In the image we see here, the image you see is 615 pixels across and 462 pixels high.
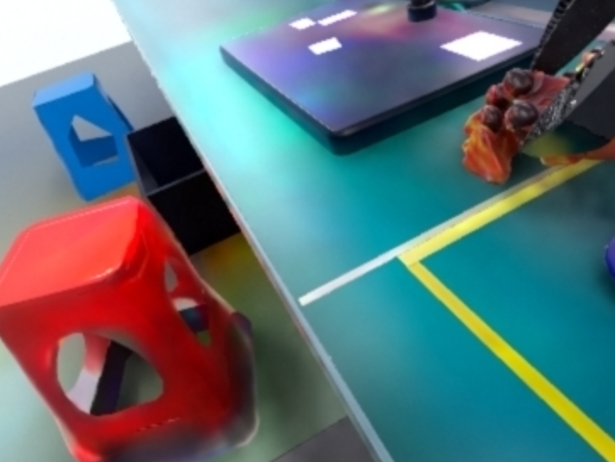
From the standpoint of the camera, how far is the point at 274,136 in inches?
17.48

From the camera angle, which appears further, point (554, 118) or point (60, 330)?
point (60, 330)

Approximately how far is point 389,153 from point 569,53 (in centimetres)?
14.3

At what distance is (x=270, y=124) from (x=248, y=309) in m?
0.95

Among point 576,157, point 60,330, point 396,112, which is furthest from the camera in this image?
point 60,330

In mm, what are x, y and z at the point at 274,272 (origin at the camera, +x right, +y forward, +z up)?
(-20, 293, -27)

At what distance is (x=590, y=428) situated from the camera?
0.17 metres

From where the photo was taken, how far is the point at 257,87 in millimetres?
537

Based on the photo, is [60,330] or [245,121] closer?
[245,121]

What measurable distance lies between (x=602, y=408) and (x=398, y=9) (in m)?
0.55

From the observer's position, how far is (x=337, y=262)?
285mm

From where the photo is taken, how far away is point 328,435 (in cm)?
69.1

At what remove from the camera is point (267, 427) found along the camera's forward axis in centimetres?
103.7

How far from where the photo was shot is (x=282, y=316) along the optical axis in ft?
4.21

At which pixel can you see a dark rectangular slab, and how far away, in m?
[327,56], 0.516 m

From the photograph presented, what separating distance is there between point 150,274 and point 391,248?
2.247 feet

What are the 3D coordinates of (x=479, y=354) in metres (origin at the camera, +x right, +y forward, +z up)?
(0.085, 0.211, -0.060)

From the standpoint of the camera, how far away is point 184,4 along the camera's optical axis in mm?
1094
